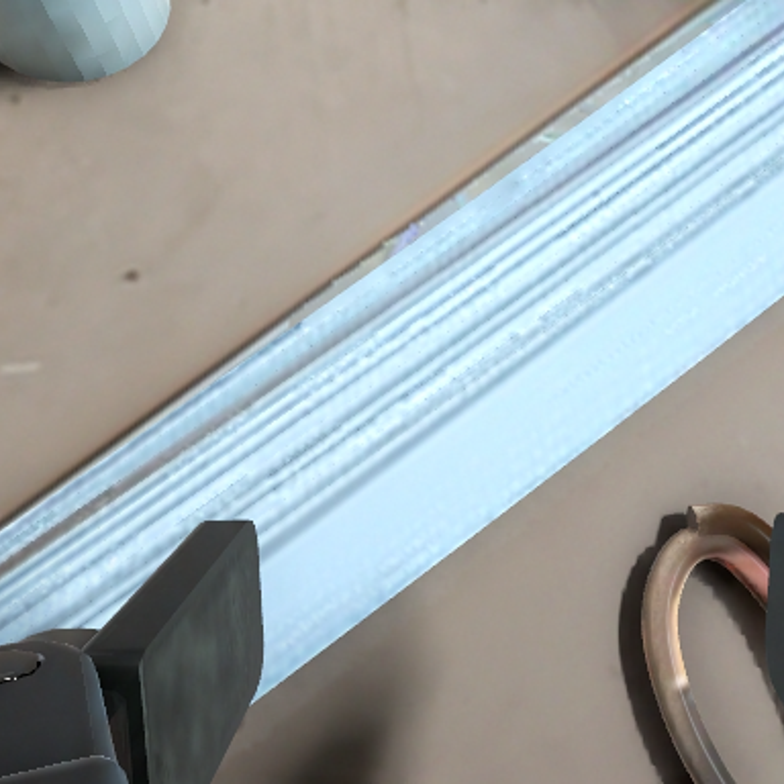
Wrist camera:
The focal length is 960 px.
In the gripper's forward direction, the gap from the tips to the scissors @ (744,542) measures 0.054 m.
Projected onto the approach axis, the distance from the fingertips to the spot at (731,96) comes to 0.105 m.
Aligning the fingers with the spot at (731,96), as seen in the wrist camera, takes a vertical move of 0.070 m up.
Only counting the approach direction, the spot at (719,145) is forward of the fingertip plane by 0.098 m.
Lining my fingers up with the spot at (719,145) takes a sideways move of 0.045 m right.
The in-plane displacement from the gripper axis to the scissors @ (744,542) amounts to 0.044 m right and 0.016 m down.
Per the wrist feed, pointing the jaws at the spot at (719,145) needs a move up.
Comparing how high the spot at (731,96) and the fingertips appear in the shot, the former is higher.
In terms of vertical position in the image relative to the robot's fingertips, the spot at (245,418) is further up.
